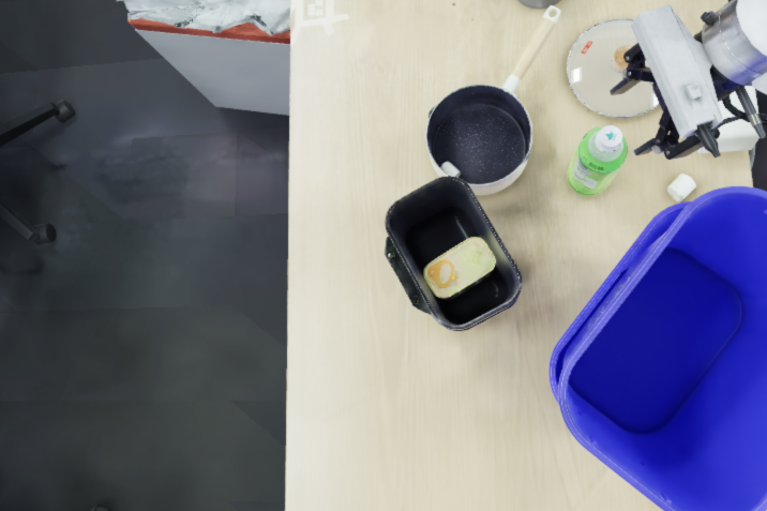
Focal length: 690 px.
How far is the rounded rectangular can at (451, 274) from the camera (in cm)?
96.8
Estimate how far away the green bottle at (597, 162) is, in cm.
96.0
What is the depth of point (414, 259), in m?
1.060
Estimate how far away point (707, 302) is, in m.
0.902
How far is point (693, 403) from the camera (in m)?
0.861
